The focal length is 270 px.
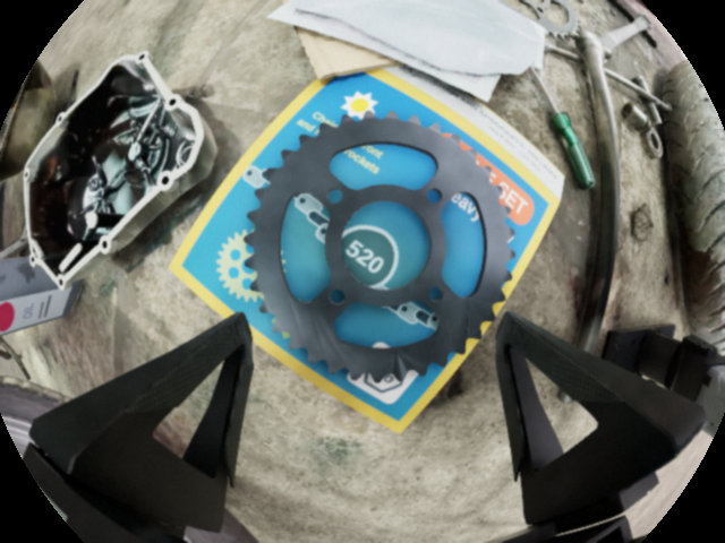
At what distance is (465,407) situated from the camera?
0.789 ft

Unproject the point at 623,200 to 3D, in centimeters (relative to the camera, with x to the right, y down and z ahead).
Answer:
(32.5, -8.8, 21.2)

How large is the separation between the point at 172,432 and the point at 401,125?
0.443 meters

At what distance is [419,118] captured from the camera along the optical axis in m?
0.169

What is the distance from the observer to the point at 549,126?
207 mm

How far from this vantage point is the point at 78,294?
9.44 inches

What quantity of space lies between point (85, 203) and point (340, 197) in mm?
323

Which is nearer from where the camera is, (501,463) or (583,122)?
(583,122)

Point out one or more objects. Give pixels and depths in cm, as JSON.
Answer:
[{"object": "blue kit box", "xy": [538, 200], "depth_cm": 17.6}, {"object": "green handled screwdriver", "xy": [582, 171], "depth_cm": 19.3}, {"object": "engine cover", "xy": [103, 153], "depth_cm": 18.9}, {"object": "white paper sheet", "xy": [480, 85], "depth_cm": 15.9}, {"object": "black sprocket", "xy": [451, 170], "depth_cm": 16.7}]

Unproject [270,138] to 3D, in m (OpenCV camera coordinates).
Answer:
(-0.066, -0.095, 0.168)

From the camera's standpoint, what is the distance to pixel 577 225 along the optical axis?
21.8 centimetres

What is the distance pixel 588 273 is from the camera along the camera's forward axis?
223mm

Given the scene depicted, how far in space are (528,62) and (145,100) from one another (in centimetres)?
39.8

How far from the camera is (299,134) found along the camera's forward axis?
169 mm

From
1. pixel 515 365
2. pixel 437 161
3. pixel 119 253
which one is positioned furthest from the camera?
pixel 119 253

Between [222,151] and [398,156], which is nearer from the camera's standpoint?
[398,156]

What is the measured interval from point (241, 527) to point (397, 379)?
28.5 cm

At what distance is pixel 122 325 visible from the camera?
24.1 centimetres
